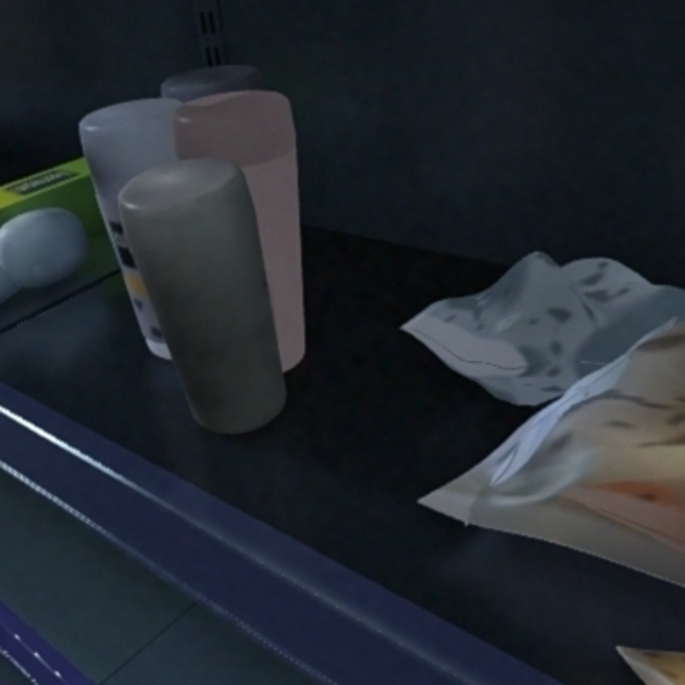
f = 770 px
Along the viewing direction, how far away is the light grey scanner at x=46, y=231? (Unit: centimetres) Just the number.
57.7
For pixel x=529, y=465 and pixel x=245, y=189, whose distance to the camera is larger?
pixel x=245, y=189
Tell me: the grey-green tumbler at x=229, y=309 or pixel x=289, y=266, which is nearer the camera?
grey-green tumbler at x=229, y=309
What's the spatial distance between pixel x=527, y=354 and the grey-green tumbler at x=229, y=309? (Unit: centimetres) Just the number.
14.1
At what distance from the camera does pixel x=39, y=266 appear? (Unit: centimetres) Just the number.
57.8
